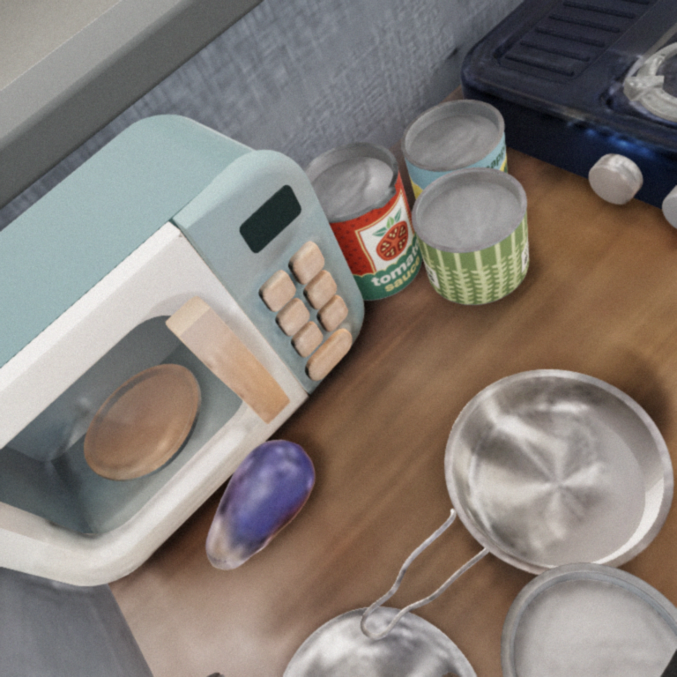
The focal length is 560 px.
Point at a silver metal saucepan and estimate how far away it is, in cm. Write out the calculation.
Location: (592, 490)
Endpoints: (472, 399), (523, 570)
Apparent span = √((523 − 472)² + (570 − 399)²) = 178 px
Real span ≈ 8.2 cm
Distance = focal length × real span ÷ apparent span = 560 × 8.2 ÷ 178 = 25.8 cm
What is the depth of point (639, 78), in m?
0.330
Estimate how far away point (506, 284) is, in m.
0.332
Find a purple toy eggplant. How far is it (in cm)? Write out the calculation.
Location: (289, 482)
Endpoints: (211, 564), (300, 446)
Apparent span = √((300 − 211)² + (564 − 446)²) = 148 px
Real span ≈ 7.3 cm
Distance = focal length × real span ÷ apparent span = 560 × 7.3 ÷ 148 = 27.6 cm
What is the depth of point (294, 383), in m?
0.325
